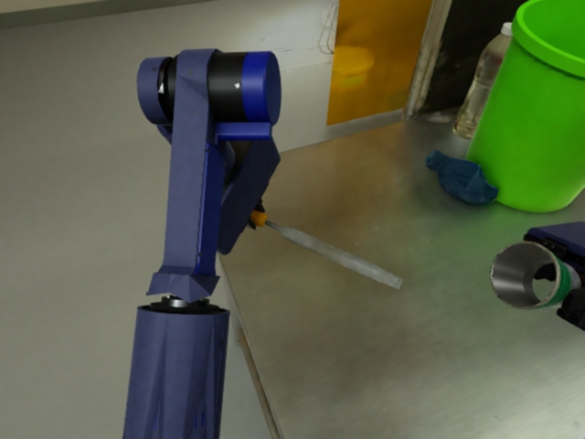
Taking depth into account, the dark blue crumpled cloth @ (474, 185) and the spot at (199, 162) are 715 millimetres apart.
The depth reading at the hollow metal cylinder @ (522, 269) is 377 millimetres.
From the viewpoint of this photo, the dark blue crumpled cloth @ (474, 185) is 844 millimetres away.
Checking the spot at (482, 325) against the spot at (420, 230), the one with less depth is the spot at (482, 325).
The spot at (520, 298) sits 363 millimetres from the camera.
